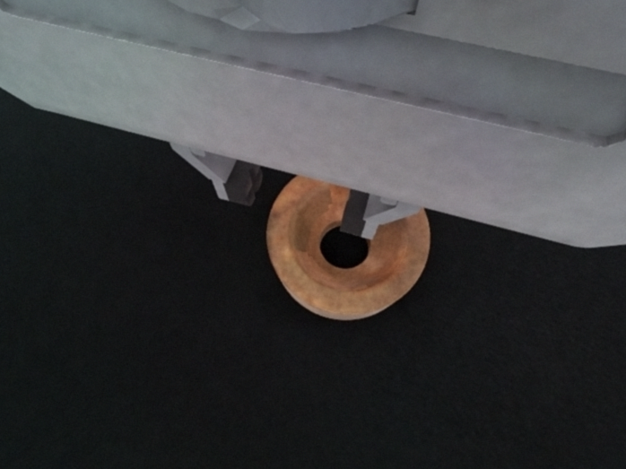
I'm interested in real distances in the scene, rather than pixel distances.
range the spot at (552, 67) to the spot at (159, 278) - 0.196 metres
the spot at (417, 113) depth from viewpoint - 0.081 metres
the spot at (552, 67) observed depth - 0.067 metres
